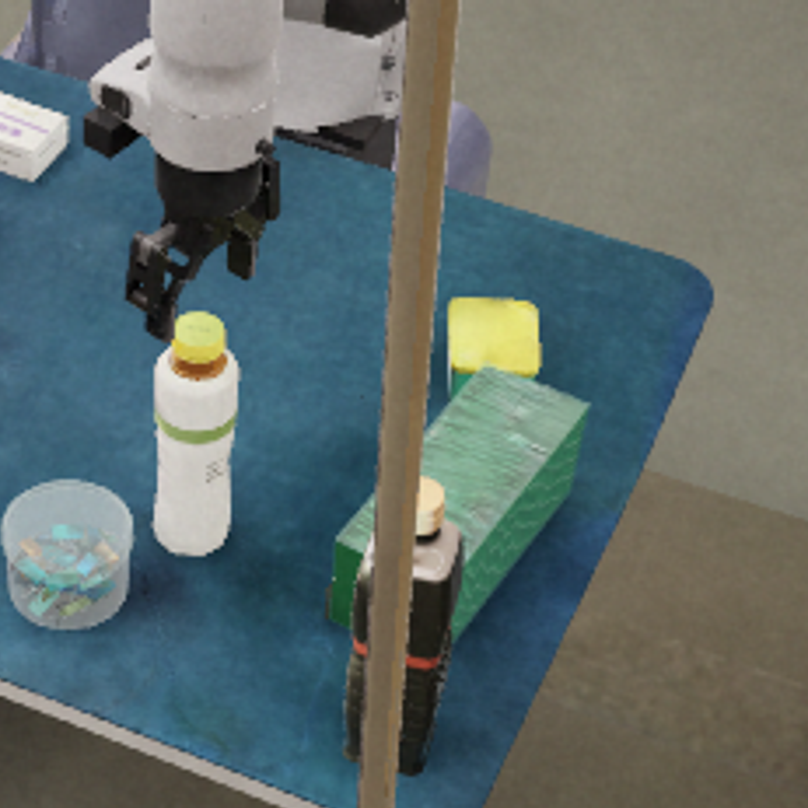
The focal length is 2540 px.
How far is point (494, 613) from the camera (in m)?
1.991
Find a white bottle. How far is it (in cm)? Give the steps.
Pixel: (190, 445)
Opposite edges: (158, 451), (229, 451)
Span in pixels = 229 - 158 = 71 px
Real span: about 5.5 cm
Distance = focal length * real span / span in pixels = 2540 * 5.5 / 71 = 196.8 cm
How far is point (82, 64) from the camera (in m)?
2.667
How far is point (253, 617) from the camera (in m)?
1.989
